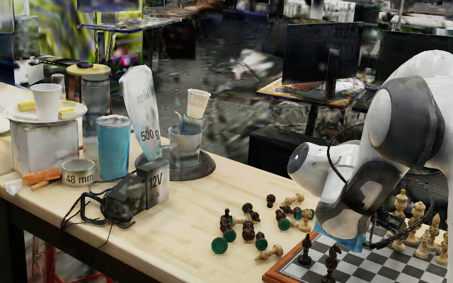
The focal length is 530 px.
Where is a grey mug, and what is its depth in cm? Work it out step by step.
Location: (189, 146)
Opposite edges: (169, 144), (200, 148)
Apparent size = √((200 − 169)² + (148 − 144)²) = 31 px
Physical size ≈ 9.0 cm
Distance from the camera = focal length × physical size ÷ apparent size = 530 × 9.0 ÷ 31 = 153.9 cm
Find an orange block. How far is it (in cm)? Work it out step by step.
Location: (32, 177)
Opposite edges: (23, 180), (60, 172)
Apparent size = √((60 − 23)² + (180 − 172)²) = 38 px
Physical size ≈ 9.9 cm
Distance from the camera = focal length × physical size ÷ apparent size = 530 × 9.9 ÷ 38 = 138.1 cm
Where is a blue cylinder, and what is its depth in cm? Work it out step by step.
Location: (107, 140)
Opposite edges: (97, 148), (130, 146)
Apparent size = √((130 − 97)² + (148 − 146)²) = 33 px
Physical size ≈ 8.9 cm
Distance from the camera = focal length × physical size ÷ apparent size = 530 × 8.9 ÷ 33 = 142.9 cm
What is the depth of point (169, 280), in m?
1.128
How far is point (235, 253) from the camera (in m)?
1.204
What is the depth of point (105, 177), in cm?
150.6
